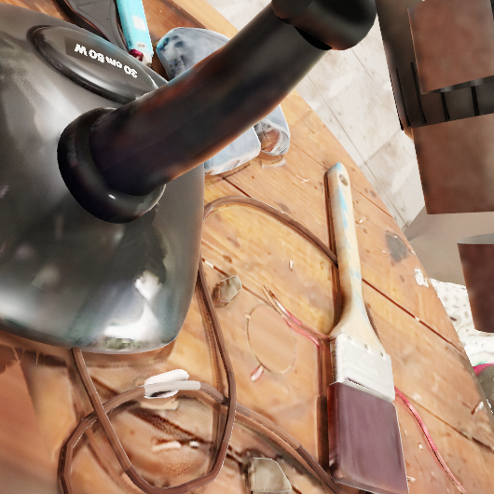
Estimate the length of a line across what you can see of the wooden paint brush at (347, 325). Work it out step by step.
Physical size: about 27.8 cm
Endpoints: (327, 173), (370, 492)
Size in pixels = sqrt((370 - 327)^2 + (492 - 173)^2) = 322 px
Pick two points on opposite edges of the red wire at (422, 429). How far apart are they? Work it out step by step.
Physical size: about 9.9 cm
Endpoints: (396, 386), (460, 488)
Size in pixels = sqrt((460 - 396)^2 + (488 - 386)^2) = 120 px
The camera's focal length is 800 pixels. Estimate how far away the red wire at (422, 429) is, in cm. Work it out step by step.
Depth = focal length * physical size / size in pixels = 800 * 9.9 / 120 = 66.0 cm
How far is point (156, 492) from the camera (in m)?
0.458
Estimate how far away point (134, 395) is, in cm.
48.0
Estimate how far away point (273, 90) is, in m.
0.398
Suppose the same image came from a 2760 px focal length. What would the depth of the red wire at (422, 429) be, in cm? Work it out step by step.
Depth = focal length * physical size / size in pixels = 2760 * 9.9 / 120 = 227.7 cm
